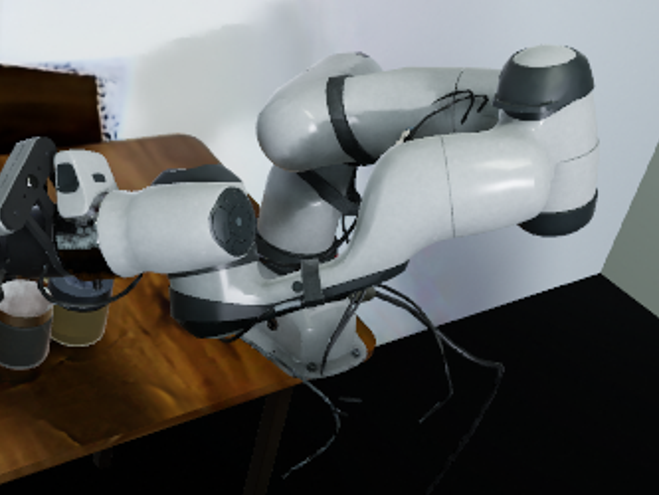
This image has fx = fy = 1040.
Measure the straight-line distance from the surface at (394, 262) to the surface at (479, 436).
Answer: 150.6 cm
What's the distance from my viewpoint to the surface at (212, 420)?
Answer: 235.5 cm
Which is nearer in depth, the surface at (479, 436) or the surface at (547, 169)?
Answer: the surface at (547, 169)
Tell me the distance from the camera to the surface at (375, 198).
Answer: 107.8 cm
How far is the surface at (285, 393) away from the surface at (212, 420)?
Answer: 81.3 cm
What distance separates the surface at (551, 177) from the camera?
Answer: 112.8 cm
